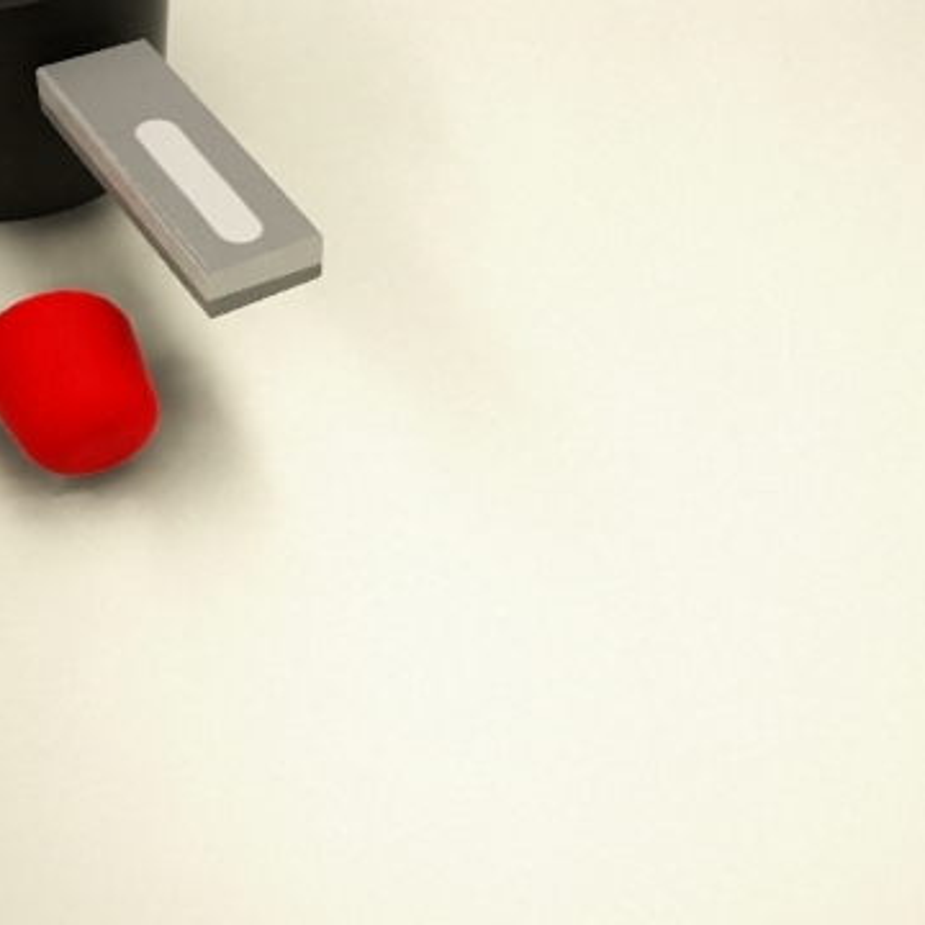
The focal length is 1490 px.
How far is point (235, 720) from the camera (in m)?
0.302
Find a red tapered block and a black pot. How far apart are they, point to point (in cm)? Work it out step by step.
Red tapered block: pixel (88, 378), depth: about 30.9 cm
Black pot: pixel (14, 98), depth: about 33.6 cm
Gap in the image plane: about 7.0 cm
Depth gap = 33.6 - 30.9 = 2.7 cm
Straight-line distance = sqrt(gap in the image plane^2 + depth gap^2) = sqrt(7.0^2 + 2.7^2) = 7.5 cm
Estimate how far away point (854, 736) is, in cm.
32.4
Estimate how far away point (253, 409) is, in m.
0.350
